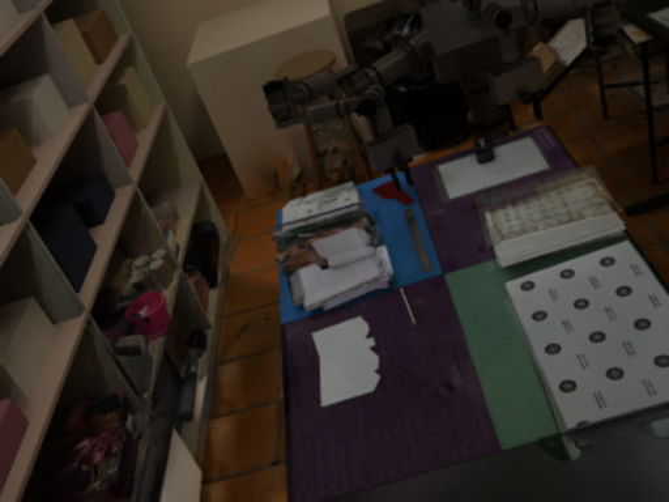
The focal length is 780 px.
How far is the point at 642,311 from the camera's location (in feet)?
5.463

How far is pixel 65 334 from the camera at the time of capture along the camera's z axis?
2.239m

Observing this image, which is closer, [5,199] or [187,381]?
[5,199]

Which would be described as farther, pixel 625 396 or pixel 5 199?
pixel 5 199

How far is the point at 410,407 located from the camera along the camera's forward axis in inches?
66.02

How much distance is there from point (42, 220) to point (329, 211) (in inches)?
36.71

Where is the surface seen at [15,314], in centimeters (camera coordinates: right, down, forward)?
(-87.8, 17.4, 214.2)

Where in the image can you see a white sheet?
(510,167)

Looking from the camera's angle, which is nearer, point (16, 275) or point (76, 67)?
point (16, 275)

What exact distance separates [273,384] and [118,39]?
5.315 ft

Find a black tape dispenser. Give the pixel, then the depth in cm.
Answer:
(485, 144), 242.4 cm

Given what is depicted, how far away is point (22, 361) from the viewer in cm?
205.5

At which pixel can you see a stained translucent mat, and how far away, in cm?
[558,211], 199.8 cm

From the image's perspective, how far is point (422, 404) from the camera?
5.486ft

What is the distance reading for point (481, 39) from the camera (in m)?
2.358

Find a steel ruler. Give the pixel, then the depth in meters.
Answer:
(422,255), 2.104 meters

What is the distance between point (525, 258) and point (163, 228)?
6.188 feet

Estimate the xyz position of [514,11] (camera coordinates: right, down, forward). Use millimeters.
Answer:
(474, -632, 2056)

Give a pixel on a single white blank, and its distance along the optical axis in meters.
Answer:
(350, 358), 1.859 meters

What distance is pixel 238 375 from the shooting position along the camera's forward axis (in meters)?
3.244

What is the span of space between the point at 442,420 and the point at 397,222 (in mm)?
789

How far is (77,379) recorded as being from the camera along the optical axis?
2.426 m
